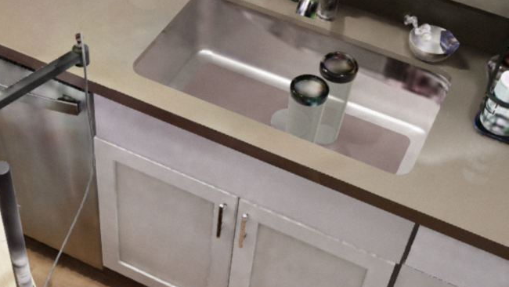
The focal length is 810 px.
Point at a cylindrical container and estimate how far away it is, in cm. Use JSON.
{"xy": [308, 96], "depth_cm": 193.7}
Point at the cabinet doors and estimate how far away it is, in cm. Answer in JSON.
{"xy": [193, 247], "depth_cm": 226.0}
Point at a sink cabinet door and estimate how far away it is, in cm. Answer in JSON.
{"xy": [307, 270], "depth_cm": 208.7}
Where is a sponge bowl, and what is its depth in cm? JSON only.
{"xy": [427, 38], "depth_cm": 205.5}
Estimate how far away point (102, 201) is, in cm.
230.7
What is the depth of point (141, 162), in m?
2.101
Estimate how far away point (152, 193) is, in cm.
218.3
